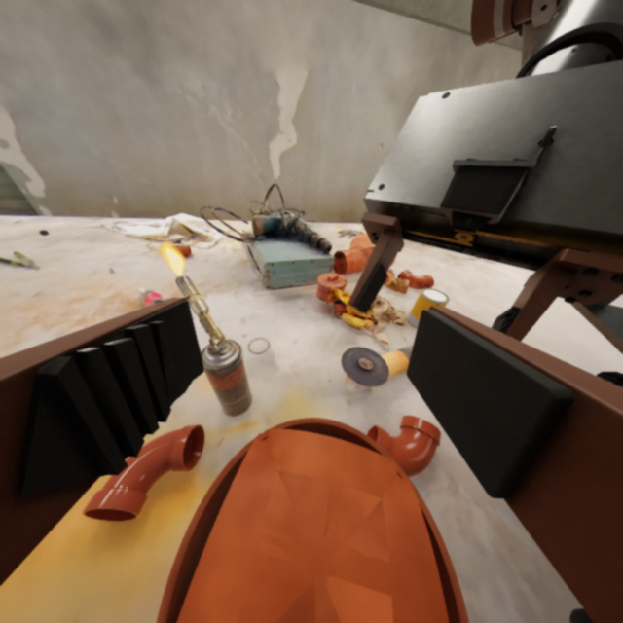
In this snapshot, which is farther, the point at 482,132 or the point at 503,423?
the point at 482,132

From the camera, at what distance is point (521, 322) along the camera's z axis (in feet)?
0.30

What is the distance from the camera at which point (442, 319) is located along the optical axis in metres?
0.05

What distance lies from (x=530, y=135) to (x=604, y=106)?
0.02 m

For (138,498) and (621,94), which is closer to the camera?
(621,94)

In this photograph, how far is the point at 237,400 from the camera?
370 mm

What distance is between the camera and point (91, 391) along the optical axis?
0.109 ft

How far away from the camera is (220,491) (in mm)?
93

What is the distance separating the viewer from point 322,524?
7.4 centimetres

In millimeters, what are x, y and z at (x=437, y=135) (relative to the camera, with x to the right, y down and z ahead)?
(83, -115, 125)

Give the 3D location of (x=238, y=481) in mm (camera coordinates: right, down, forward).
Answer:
(-32, 75, 84)

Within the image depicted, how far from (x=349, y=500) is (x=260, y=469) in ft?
0.14

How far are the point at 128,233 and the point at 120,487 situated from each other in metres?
1.34

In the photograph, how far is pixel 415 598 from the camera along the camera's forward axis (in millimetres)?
63

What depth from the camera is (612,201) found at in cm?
8.0

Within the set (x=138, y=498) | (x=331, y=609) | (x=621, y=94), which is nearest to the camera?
(x=331, y=609)

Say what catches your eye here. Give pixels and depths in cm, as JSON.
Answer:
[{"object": "yellow angle grinder", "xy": [365, 372], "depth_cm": 40.3}, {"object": "blue grey toolbox", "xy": [302, 265], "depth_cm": 77.1}, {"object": "blowtorch", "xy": [228, 391], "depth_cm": 34.2}, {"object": "orange pipe elbow", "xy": [166, 458], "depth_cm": 29.8}, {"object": "crumpled white cloth", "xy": [188, 234], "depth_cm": 110.6}]

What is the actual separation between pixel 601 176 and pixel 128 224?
5.738 feet
